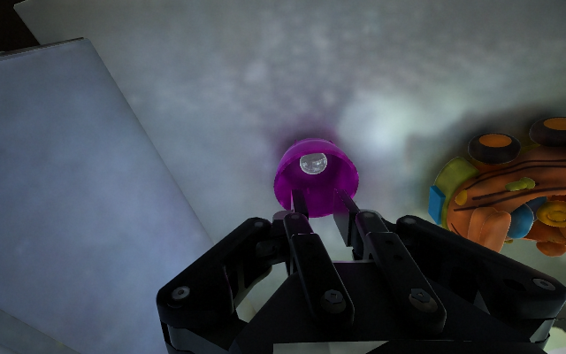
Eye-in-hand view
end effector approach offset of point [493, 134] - 1 in
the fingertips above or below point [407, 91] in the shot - below
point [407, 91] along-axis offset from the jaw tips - 1 in
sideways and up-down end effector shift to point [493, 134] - right: 5 in, up: 2 in
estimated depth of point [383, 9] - 6 in
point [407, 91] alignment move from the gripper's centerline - right: 3 in, up: 3 in
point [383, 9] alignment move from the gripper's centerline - right: 1 in, up: 5 in
